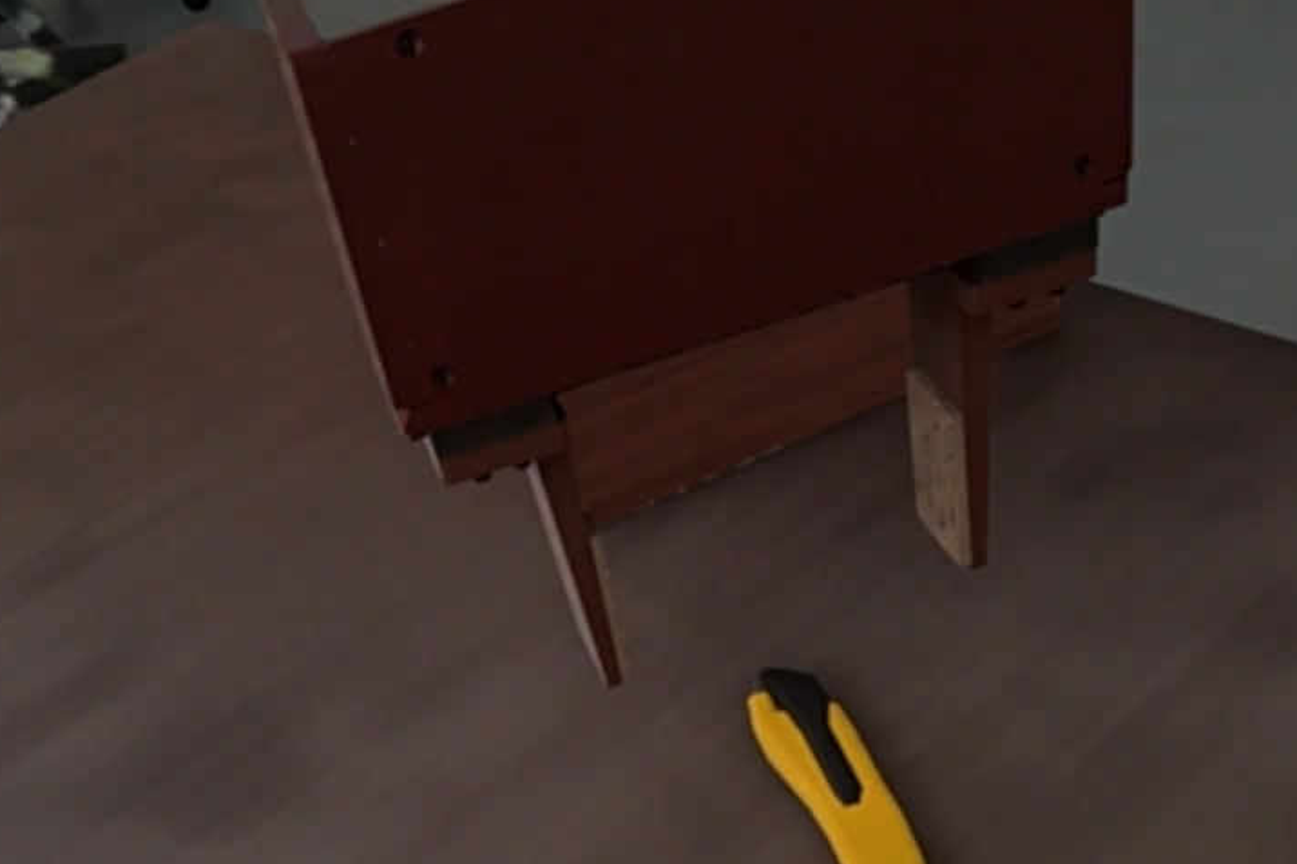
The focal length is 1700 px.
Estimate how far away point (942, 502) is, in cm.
36.5
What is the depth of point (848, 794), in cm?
36.3
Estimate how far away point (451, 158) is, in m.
0.28
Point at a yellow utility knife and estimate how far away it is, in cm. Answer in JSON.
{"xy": [825, 761], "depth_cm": 37.1}
